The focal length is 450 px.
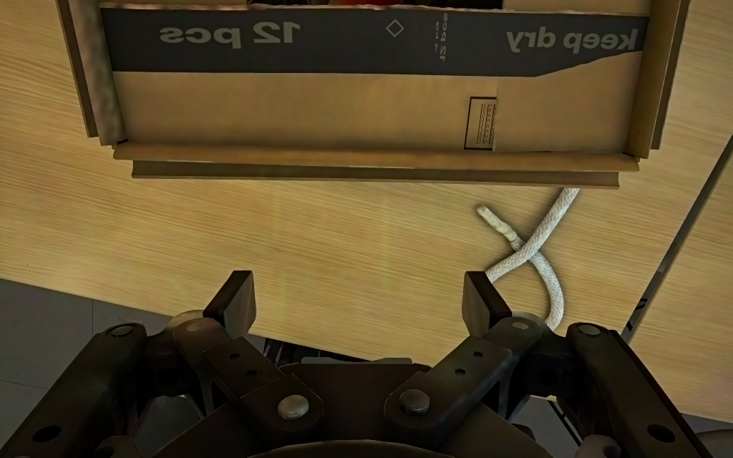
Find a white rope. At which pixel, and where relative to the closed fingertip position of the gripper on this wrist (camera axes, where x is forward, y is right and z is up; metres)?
(497, 271), offset (0.388, 0.173, -0.035)

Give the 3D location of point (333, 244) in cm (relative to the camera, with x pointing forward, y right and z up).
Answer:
(58.6, -4.4, -2.0)

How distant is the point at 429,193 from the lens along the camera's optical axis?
0.560 meters

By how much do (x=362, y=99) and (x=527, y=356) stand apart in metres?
0.195

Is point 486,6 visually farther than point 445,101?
Yes

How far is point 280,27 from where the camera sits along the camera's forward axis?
261mm

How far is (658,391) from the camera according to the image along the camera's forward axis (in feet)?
0.344

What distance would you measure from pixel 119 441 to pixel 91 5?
0.257m

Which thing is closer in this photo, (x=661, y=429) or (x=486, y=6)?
(x=661, y=429)

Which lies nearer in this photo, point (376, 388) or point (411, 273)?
point (376, 388)

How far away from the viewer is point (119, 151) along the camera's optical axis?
0.896 feet

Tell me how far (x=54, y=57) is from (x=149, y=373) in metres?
0.529

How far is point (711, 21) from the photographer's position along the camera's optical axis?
1.603 feet

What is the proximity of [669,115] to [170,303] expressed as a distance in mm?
679

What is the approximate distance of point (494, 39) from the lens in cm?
26.5

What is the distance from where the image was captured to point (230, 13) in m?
0.258

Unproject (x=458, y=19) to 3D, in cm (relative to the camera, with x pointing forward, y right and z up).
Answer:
(26.0, 5.4, 12.2)

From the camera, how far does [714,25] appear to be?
49.0 cm
